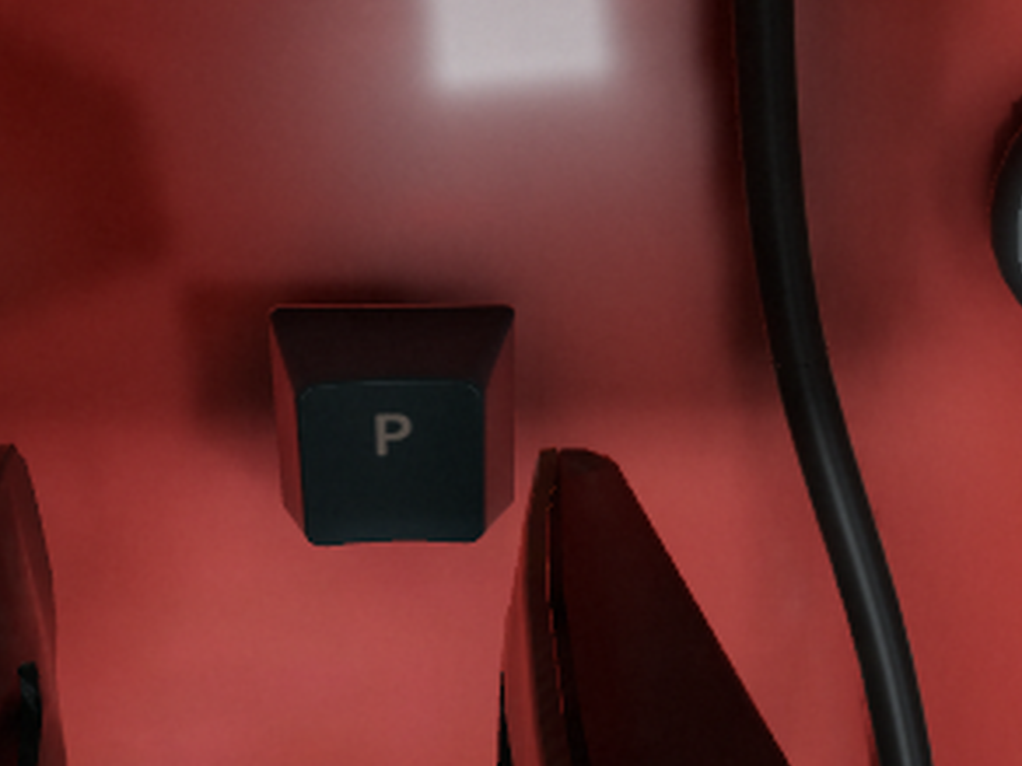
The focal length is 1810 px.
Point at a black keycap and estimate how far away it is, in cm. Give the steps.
Location: (376, 400)
Edges: (276, 424), (513, 424)
Size in pixels = 513 - 276 = 237 px
Real size: about 1.7 cm
Depth = focal length * real size / size in pixels = 1810 * 1.7 / 237 = 13.0 cm
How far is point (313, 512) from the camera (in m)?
0.129
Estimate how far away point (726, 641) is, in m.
0.150
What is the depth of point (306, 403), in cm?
12.4
